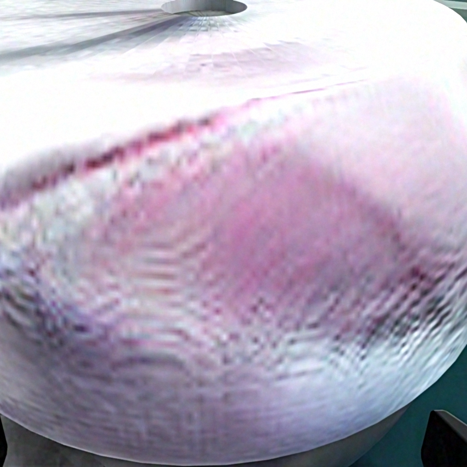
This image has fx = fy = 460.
the point at (62,466) L/R of the jaws: left
the point at (466,393) L/R of the jaws: right
the point at (333,4) L/R of the jaws: right
